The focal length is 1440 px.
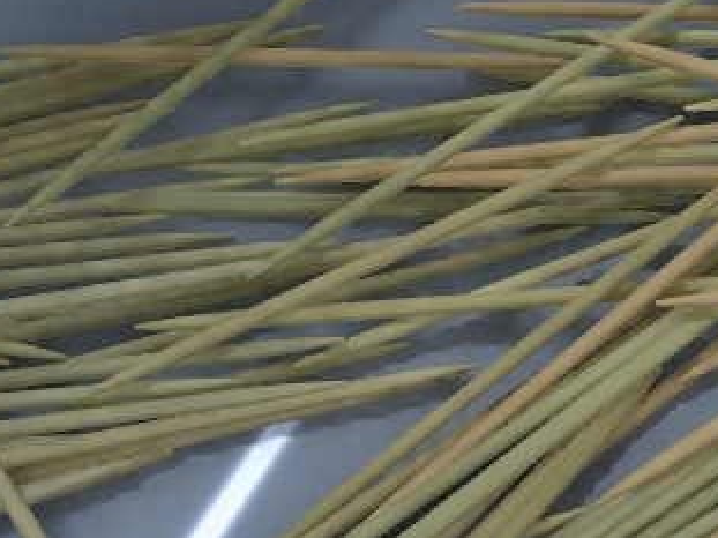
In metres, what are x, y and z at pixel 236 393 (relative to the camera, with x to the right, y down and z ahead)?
(-0.011, 0.011, 0.131)

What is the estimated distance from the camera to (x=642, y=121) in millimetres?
146

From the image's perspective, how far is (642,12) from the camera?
147mm

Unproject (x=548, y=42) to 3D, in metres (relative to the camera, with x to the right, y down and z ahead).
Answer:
(0.019, -0.023, 0.145)

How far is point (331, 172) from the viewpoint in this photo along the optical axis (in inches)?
5.44

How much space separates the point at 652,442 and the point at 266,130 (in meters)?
0.05

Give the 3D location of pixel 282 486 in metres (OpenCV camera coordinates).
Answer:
(-0.007, 0.020, 0.132)

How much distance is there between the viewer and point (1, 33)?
0.529 ft

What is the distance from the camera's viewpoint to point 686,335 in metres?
0.13

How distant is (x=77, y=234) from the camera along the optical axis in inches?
5.72

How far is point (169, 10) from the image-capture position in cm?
16.0

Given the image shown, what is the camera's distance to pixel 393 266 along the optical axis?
0.14 m

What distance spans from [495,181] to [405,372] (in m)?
0.02

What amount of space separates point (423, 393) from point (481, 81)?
36mm

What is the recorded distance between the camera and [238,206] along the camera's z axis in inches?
5.67
